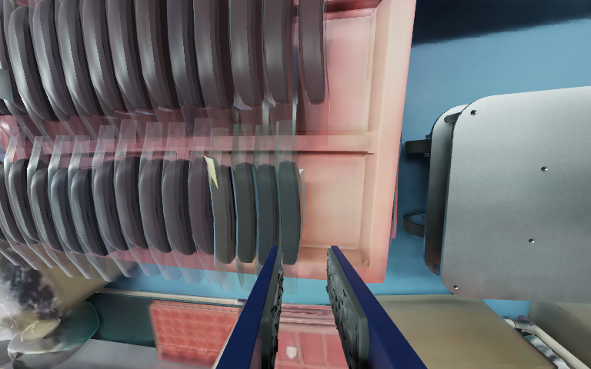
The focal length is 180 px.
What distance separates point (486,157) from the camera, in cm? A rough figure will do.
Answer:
42 centimeters
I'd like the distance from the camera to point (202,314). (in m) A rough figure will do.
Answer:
0.96 meters
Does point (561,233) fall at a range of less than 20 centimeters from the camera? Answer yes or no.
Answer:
no
